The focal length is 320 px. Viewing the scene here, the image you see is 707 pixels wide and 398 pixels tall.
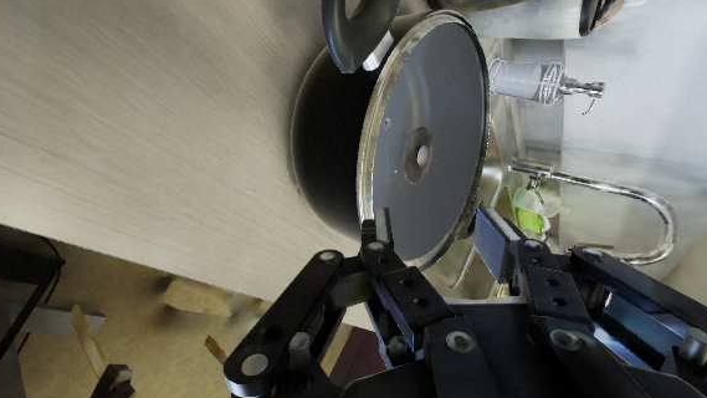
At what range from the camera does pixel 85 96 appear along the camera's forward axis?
0.651ft

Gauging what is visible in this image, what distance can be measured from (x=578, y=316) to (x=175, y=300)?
4.721 feet

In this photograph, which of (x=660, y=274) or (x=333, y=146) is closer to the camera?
(x=333, y=146)

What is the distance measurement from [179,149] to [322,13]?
0.473ft

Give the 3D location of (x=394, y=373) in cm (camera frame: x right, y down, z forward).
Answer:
(1.0, 4.2, 7.5)

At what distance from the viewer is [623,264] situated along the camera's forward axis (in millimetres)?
108

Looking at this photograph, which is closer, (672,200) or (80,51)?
(80,51)

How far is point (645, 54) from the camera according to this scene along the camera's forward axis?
0.583 metres

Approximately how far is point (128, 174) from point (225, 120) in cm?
8.0

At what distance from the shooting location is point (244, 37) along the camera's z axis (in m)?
0.260

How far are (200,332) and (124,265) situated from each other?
1.493ft

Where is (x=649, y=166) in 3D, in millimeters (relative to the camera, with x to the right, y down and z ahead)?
(785, -86, 817)

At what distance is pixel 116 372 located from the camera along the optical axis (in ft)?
1.247

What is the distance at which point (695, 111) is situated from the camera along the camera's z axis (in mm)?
629

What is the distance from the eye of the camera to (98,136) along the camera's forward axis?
0.681 feet

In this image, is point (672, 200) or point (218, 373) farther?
point (218, 373)

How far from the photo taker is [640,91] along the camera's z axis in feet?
2.137

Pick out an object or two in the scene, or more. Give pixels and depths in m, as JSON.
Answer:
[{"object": "chrome sink faucet spout", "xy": [666, 208], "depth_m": 0.677}, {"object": "clear soap dispenser", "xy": [552, 85], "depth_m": 0.557}, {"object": "clear glass pot lid", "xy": [418, 154], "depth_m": 0.321}]
